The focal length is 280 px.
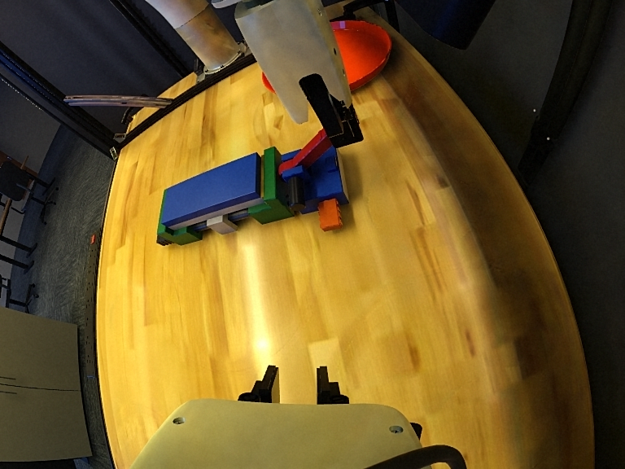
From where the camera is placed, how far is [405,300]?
0.271m

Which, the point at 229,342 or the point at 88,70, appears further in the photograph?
the point at 88,70

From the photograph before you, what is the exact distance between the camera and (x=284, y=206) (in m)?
0.325

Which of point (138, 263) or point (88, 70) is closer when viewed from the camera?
point (138, 263)

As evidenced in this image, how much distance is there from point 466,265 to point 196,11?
66.7 centimetres

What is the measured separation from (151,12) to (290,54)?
1164 millimetres

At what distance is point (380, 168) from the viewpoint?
1.097ft

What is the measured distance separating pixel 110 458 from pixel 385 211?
68.6 centimetres

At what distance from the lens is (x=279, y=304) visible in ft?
1.043

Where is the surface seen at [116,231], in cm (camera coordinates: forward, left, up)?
(50.2, 43.0, 0.6)

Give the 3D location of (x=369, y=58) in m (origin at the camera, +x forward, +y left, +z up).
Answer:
(0.413, -0.100, 0.311)

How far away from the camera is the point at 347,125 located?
23.5 cm

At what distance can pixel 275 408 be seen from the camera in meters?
0.098

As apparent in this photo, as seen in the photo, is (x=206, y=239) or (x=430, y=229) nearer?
(x=430, y=229)

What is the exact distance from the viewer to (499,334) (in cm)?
22.3

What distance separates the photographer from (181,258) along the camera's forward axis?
0.399 m

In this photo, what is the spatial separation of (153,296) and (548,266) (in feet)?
1.811

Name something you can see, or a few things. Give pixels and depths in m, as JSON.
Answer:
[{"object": "lever", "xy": [316, 148], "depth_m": 0.281}, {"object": "pin", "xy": [295, 188], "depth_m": 0.299}, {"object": "blue rectangular block", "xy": [187, 195], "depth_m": 0.347}]
